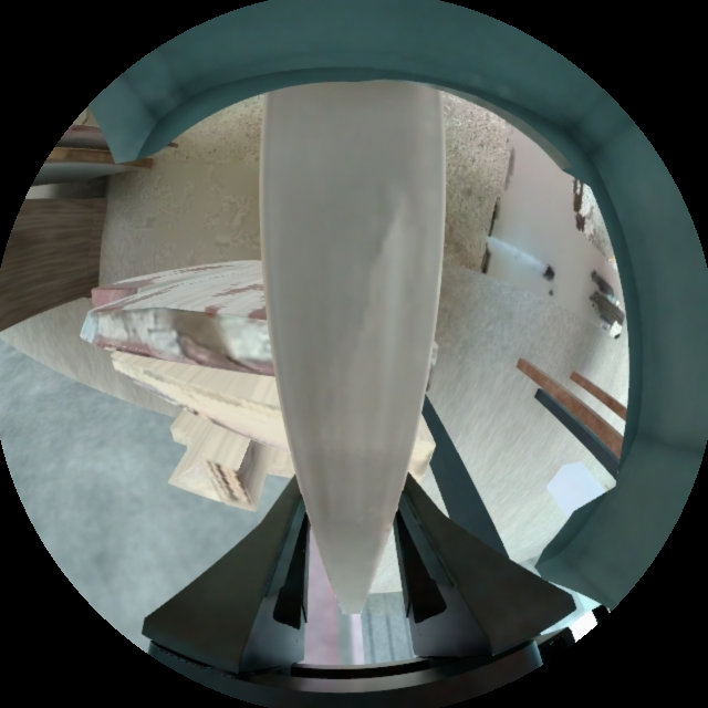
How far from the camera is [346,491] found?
7.1 cm

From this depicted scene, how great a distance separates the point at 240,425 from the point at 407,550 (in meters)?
0.107

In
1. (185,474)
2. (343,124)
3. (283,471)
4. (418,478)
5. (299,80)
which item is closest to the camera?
(299,80)

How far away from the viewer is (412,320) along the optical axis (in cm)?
4.8

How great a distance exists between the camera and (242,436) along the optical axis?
0.133m

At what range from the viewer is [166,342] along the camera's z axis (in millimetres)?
104

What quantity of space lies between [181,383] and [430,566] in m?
0.141

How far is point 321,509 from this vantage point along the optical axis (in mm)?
76

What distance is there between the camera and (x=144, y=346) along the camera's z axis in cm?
10.4

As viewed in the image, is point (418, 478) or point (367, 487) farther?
point (418, 478)

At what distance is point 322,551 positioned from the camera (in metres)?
0.097

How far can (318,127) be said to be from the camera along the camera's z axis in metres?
0.031

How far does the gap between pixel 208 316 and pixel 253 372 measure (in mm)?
34

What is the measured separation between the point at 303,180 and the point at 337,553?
0.146m

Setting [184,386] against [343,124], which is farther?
[184,386]

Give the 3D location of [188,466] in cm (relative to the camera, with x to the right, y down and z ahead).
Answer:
(-9.4, 6.4, 11.1)

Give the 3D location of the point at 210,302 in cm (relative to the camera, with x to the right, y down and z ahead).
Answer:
(-7.3, -2.6, 11.2)
